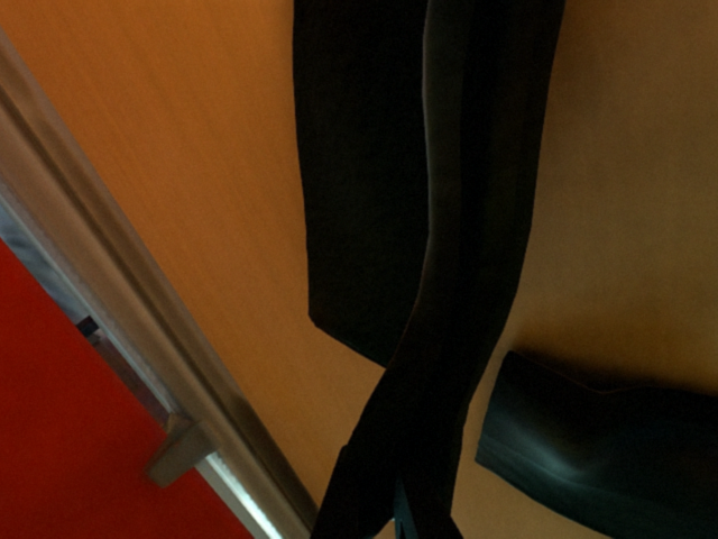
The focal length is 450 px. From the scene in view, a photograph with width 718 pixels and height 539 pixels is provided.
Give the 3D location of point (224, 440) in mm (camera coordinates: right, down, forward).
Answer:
(-163, 208, 538)

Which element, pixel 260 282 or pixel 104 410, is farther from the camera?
pixel 104 410

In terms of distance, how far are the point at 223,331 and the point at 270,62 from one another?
11.50 inches

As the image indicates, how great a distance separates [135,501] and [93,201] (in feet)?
1.080

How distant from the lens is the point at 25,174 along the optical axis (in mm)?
358

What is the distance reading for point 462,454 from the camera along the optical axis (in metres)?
0.330

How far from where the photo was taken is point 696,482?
20.8cm

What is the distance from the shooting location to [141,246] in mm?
430

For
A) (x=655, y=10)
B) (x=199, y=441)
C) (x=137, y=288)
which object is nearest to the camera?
(x=655, y=10)

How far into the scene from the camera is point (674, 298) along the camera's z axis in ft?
0.569

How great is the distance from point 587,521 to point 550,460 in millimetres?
78

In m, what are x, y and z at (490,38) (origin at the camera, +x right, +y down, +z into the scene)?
(0.020, -0.034, 0.067)

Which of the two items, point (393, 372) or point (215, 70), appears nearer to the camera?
point (393, 372)

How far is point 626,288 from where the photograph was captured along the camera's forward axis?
18.1 cm

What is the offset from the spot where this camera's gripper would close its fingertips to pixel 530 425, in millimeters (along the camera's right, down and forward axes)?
(82, 32, 121)

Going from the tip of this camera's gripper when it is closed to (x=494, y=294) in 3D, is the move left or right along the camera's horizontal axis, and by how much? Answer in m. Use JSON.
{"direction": "right", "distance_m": 0.020}

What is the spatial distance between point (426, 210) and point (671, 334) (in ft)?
0.376

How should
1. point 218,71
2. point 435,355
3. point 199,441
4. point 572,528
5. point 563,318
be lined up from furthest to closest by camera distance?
point 199,441 > point 572,528 > point 218,71 > point 563,318 > point 435,355

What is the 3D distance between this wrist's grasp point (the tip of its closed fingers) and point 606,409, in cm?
13.8

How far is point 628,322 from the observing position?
0.190 m

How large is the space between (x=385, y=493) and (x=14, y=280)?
1.384 feet

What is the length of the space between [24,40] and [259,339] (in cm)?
28.3

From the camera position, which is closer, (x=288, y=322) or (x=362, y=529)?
(x=362, y=529)

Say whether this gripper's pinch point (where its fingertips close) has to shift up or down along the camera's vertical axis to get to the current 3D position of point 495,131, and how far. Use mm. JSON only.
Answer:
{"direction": "up", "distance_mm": 67}

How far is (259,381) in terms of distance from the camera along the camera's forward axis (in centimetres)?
46.4

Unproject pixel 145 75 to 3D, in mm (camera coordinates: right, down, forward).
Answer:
(-127, -115, 261)

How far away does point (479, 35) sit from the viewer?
2.56 inches
